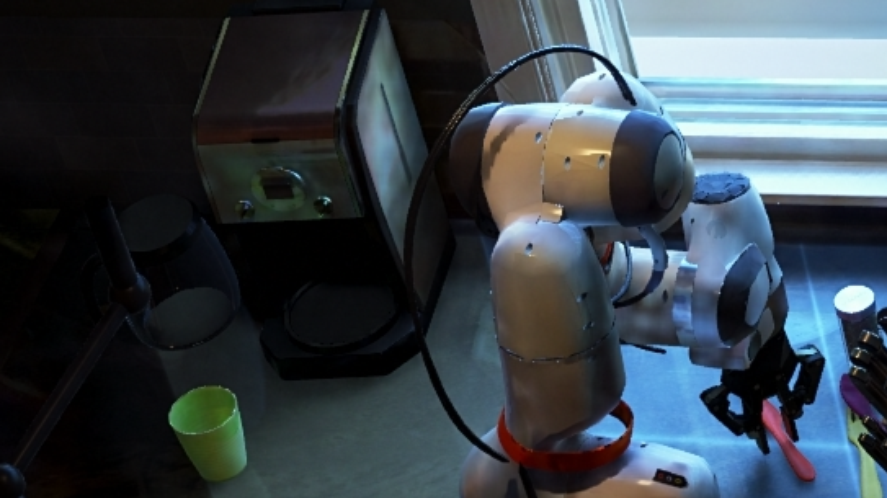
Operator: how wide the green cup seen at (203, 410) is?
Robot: 0.07 metres.
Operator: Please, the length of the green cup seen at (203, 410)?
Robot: 0.10 metres.
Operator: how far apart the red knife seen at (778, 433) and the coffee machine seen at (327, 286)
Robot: 0.59 metres.
